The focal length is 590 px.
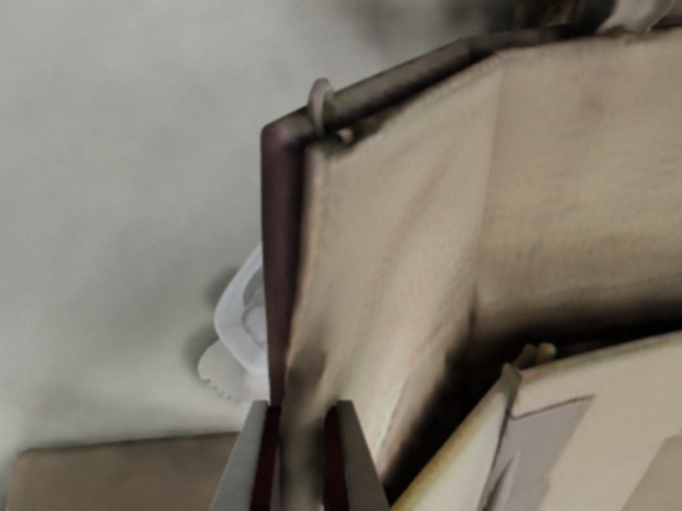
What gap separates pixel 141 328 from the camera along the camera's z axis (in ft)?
1.408

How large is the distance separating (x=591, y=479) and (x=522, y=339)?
0.273 ft

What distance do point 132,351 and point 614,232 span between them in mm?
349

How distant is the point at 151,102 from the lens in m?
0.362

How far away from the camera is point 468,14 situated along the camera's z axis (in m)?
0.433

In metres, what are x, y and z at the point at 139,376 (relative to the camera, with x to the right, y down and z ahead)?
(-0.156, 0.094, 0.447)

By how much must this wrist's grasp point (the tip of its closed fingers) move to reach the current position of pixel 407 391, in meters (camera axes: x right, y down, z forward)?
(0.029, -0.003, 0.049)

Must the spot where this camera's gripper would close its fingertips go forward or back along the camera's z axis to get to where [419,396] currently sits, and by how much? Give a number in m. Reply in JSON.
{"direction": "forward", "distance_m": 0.059}

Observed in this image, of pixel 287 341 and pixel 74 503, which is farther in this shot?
pixel 74 503

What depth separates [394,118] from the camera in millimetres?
127

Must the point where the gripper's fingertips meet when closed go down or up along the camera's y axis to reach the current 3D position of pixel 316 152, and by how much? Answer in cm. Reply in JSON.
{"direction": "up", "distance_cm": 6.4}

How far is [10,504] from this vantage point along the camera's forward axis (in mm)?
387

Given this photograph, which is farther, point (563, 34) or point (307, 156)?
point (563, 34)

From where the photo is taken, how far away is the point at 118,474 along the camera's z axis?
16.69 inches

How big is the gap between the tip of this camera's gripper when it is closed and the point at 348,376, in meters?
0.020

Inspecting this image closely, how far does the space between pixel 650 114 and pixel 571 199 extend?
0.033 m

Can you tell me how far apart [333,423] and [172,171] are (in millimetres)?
303

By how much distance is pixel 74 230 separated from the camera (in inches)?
14.78

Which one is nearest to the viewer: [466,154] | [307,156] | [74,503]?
[307,156]

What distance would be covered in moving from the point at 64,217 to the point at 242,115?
0.134 metres

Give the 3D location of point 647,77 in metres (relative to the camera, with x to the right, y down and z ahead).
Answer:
(0.091, -0.053, 0.180)

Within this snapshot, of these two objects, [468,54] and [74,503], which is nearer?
[468,54]

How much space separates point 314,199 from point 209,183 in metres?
0.304

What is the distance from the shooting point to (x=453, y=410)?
0.221 meters

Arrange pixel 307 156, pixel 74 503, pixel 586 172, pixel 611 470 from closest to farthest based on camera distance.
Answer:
pixel 307 156 < pixel 586 172 < pixel 611 470 < pixel 74 503

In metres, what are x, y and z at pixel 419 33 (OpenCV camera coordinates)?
(0.056, -0.159, 0.423)

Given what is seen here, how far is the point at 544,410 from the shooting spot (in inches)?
7.83
